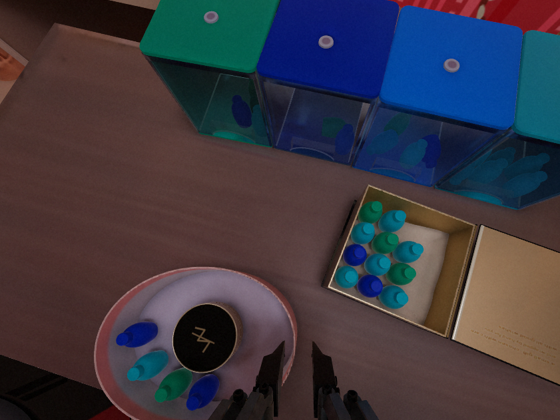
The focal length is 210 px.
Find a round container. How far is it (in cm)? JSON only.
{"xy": [200, 341], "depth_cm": 23.6}
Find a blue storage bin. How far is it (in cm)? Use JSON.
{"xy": [433, 95], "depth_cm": 19.2}
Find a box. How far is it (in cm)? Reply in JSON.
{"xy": [519, 304], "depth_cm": 21.2}
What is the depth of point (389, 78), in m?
0.196
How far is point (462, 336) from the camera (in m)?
0.208
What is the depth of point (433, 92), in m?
0.192
